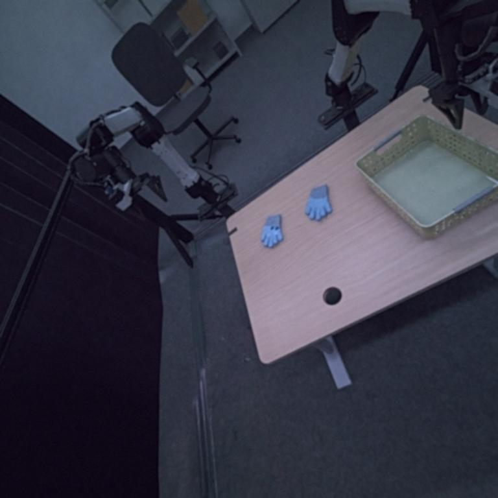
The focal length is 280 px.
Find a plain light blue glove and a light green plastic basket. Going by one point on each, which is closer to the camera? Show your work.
Plain light blue glove: pixel (316, 200), depth ≈ 88.6 cm
Light green plastic basket: pixel (439, 179), depth ≈ 70.3 cm
Comparison: 70.3 < 88.6
Closer: light green plastic basket
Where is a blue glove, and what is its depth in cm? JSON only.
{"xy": [270, 229], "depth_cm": 94.2}
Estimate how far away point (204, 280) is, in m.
1.988
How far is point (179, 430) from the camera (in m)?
1.517
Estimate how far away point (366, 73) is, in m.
2.060
